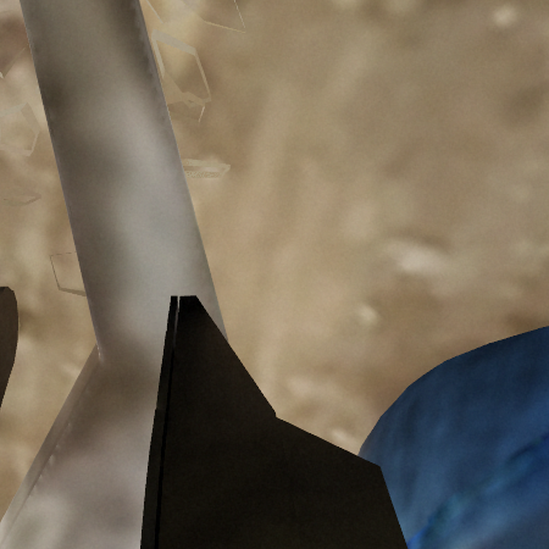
- What's the range from the camera to the spot at 75,506?
(A) 0.140 meters
(B) 0.081 meters
(C) 0.047 meters
(D) 0.027 meters
- (B)
- Judging from the image, how far is the spot at 75,506 from the spot at 193,513?
(A) 0.049 meters
(B) 0.074 meters
(C) 0.032 meters
- (A)
- In this image, is the spot at 193,513 over 0.086 meters away from the camera?
(A) Yes
(B) No
- (B)
